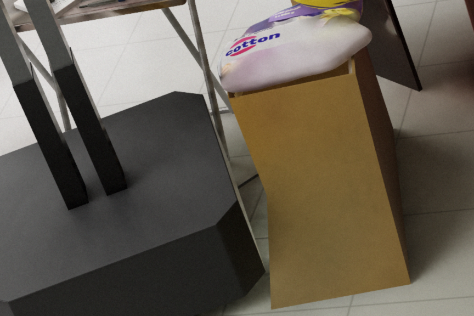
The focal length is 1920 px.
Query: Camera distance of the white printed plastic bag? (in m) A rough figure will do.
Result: 4.3
